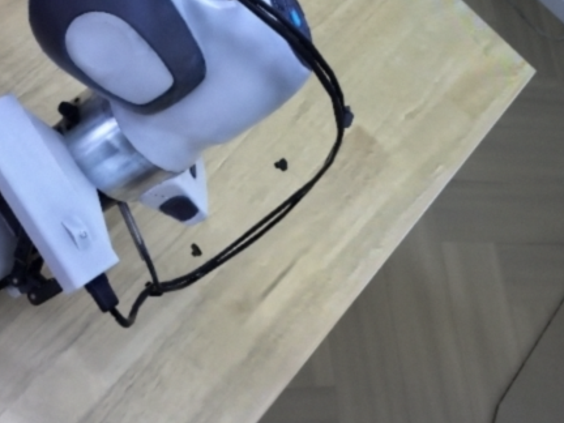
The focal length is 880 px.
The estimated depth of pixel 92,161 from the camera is 1.9 ft.
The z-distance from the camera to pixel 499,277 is 6.0 ft.
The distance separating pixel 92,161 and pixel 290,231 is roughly 1.1 ft.
